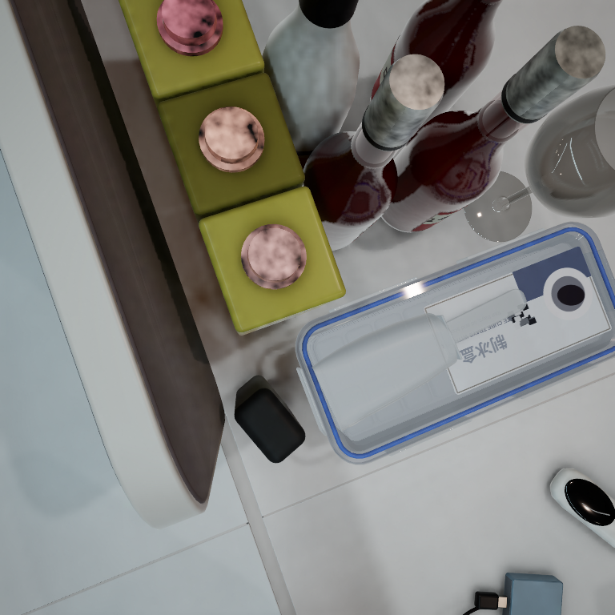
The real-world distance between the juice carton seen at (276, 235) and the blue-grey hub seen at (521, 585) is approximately 47.3 cm.
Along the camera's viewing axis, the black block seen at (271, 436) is 38.2 cm out.
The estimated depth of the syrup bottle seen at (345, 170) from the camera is 37.8 cm.
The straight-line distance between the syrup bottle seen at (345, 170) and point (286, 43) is 9.1 cm.
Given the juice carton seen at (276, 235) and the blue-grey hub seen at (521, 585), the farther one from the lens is the blue-grey hub.
